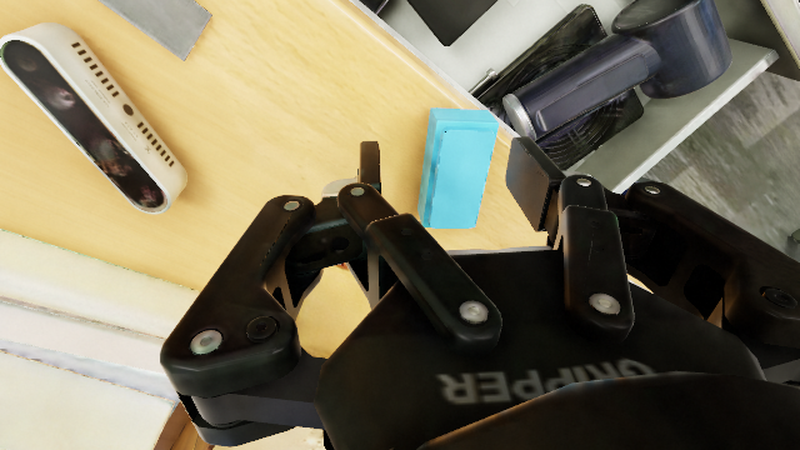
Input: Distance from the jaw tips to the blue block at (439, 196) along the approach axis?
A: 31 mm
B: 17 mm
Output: A: 31 mm
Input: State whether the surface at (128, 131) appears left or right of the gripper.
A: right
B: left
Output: B: left
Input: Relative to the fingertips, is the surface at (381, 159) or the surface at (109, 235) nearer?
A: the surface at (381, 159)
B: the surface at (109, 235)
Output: A: the surface at (381, 159)
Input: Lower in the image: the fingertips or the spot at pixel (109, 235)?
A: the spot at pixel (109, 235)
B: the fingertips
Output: A: the spot at pixel (109, 235)
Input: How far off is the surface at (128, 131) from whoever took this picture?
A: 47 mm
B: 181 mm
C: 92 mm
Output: B: 181 mm
